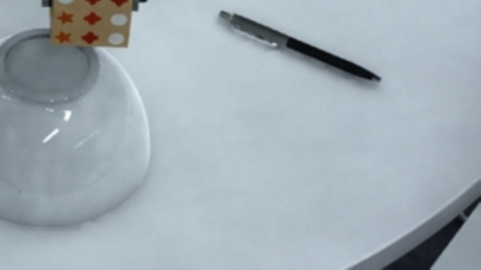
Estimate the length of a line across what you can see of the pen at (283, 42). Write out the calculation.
True span ≈ 13.5 cm
Edge pixels: (218, 15), (379, 82)
Span in the image = √((379 − 218)² + (82 − 15)²) = 174 px
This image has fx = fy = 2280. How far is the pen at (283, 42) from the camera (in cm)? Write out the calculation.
Depth = focal length × true span / span in the image = 2280 × 13.5 / 174 = 176.9 cm
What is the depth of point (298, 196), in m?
1.610
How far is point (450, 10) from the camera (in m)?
1.768
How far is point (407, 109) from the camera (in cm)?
168.2
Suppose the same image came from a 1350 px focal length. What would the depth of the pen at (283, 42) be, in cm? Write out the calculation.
Depth = focal length × true span / span in the image = 1350 × 13.5 / 174 = 104.7 cm
